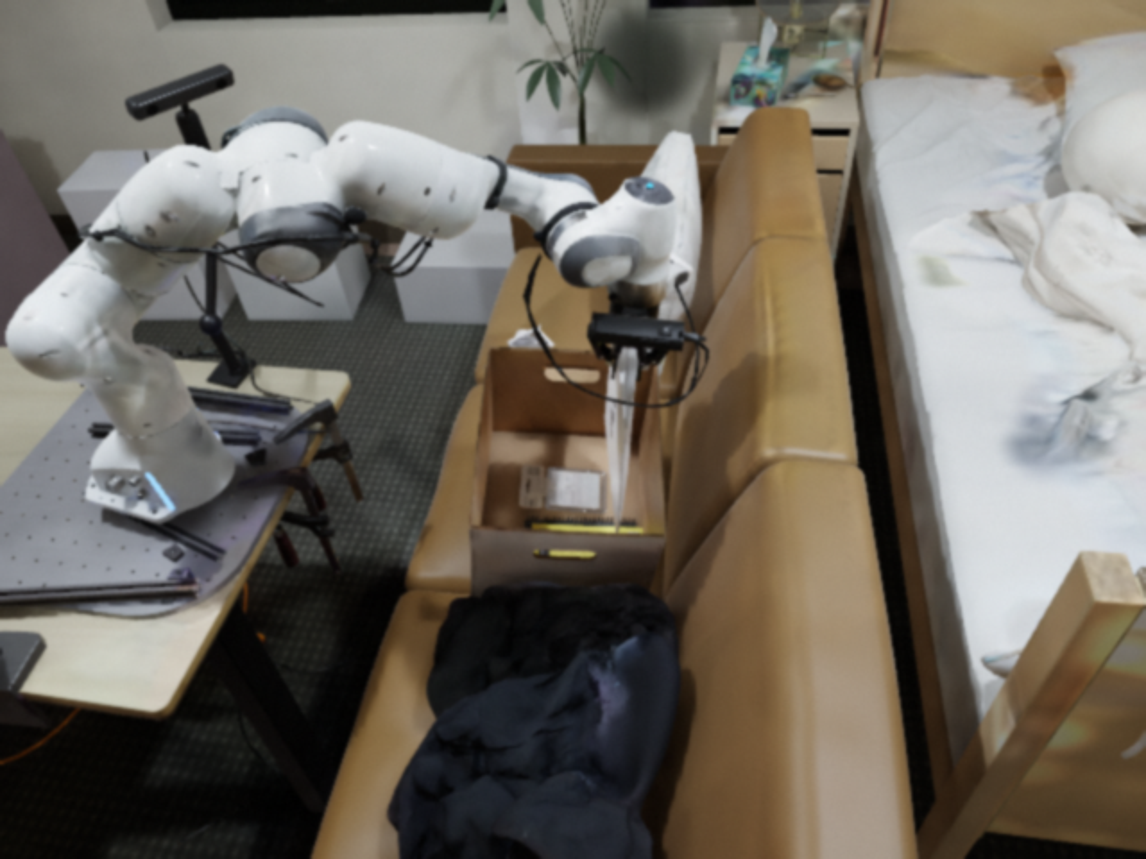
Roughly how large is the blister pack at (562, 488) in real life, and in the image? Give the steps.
Physical span ≈ 16.7 cm
Opposite edges: (521, 486), (606, 492)
Span in the image = √((606 − 521)² + (492 − 486)²) = 85 px
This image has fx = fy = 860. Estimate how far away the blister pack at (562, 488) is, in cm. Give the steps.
Depth = focal length × physical span ÷ span in the image = 860 × 16.7 ÷ 85 = 169.0 cm
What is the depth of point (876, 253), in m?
2.136
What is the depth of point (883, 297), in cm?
200.9
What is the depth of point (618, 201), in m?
1.133
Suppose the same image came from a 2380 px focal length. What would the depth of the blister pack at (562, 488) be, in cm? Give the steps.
Depth = focal length × physical span ÷ span in the image = 2380 × 16.7 ÷ 85 = 467.6 cm
